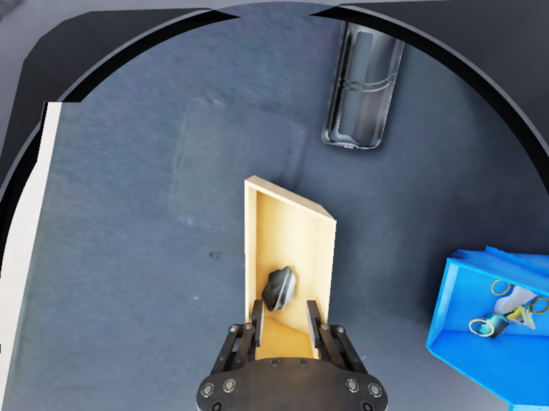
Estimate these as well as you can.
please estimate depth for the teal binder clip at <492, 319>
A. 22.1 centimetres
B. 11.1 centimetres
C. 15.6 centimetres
A. 22.1 centimetres
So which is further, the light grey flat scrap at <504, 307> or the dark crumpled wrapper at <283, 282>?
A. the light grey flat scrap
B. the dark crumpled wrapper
A. the light grey flat scrap
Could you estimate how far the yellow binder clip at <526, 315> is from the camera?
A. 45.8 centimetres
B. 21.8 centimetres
B. 21.8 centimetres
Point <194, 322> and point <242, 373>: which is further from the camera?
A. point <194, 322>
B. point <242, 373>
A. point <194, 322>
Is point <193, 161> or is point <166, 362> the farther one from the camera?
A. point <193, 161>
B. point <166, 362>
B. point <166, 362>
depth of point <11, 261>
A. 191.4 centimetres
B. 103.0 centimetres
B. 103.0 centimetres
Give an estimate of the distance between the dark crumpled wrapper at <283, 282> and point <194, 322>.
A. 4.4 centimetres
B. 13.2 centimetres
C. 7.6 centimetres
B. 13.2 centimetres
